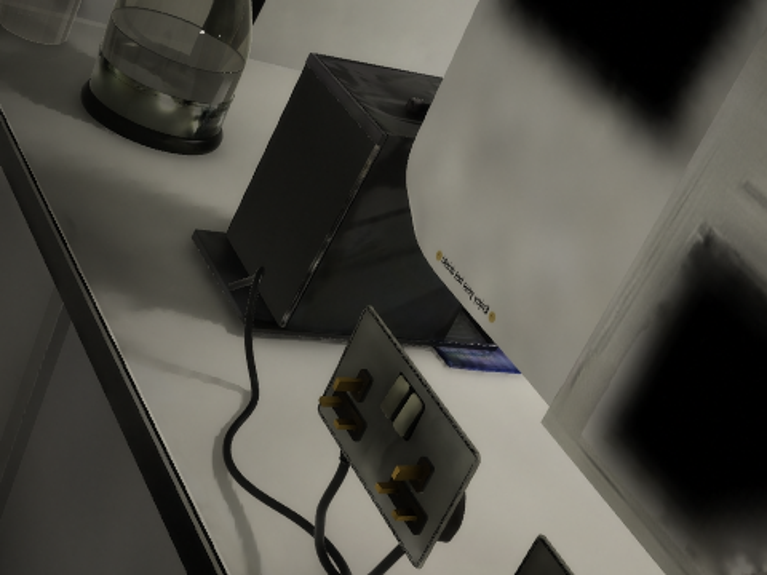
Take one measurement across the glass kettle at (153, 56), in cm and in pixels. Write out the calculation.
Real span ≈ 16.3 cm
Endpoints: (102, 40), (239, 84)
Apparent span = √((239 − 102)² + (84 − 40)²) = 144 px
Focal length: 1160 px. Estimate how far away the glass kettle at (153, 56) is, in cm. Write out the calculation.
Distance from the camera = focal length × real span ÷ apparent span = 1160 × 16.3 ÷ 144 = 131.3 cm
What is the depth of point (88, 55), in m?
1.534
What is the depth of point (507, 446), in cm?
115.8
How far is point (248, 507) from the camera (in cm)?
90.3
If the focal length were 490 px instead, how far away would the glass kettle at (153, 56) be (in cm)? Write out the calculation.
Distance from the camera = focal length × real span ÷ apparent span = 490 × 16.3 ÷ 144 = 55.5 cm
